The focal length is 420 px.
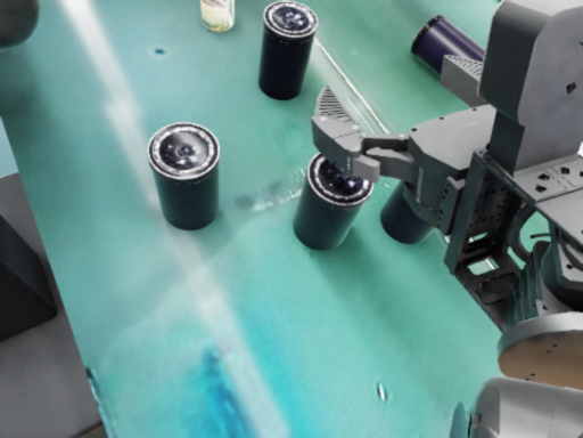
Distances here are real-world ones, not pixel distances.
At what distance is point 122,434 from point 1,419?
524 mm

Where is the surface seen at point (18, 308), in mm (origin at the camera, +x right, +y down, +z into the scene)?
(-452, 148, 702)

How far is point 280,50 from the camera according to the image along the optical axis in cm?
48.5

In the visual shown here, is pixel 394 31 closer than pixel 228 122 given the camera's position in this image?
No

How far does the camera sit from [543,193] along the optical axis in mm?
194

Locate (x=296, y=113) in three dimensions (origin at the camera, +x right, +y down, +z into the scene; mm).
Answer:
(7, -136, 546)

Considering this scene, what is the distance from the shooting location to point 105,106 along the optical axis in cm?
50.8

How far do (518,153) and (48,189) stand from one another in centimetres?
43.8

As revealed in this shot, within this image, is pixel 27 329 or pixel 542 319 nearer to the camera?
pixel 542 319

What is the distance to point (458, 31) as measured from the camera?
0.577m

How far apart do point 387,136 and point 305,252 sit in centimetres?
18.8

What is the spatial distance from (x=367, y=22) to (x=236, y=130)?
0.305m

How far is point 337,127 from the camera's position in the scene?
31.6cm

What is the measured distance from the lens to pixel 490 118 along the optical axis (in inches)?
10.88

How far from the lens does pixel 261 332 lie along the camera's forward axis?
1.329ft

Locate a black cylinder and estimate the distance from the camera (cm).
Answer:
[196, 164], 37.0 cm

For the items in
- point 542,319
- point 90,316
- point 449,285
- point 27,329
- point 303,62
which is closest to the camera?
point 542,319

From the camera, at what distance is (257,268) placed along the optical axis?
436 mm
